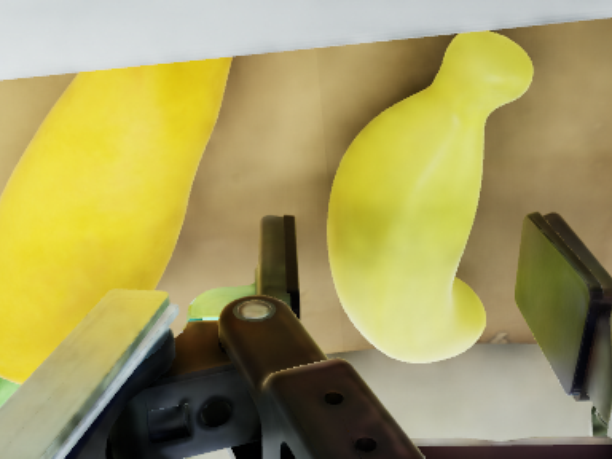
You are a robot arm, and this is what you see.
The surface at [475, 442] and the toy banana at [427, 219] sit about 6.0 centimetres from each other.
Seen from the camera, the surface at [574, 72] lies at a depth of 16.7 centimetres.
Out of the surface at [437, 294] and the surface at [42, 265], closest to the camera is the surface at [42, 265].
